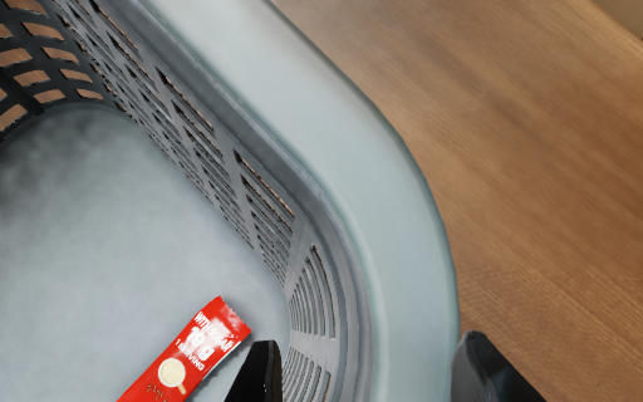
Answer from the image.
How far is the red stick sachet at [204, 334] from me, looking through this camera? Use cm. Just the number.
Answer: 36.2
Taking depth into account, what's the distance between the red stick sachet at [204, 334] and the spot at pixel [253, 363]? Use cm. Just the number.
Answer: 27.2
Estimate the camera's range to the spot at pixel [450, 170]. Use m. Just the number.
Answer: 0.417
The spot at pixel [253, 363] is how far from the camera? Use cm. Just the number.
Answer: 10.2
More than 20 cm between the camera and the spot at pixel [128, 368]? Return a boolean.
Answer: True
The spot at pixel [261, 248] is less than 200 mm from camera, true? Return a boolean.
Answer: False
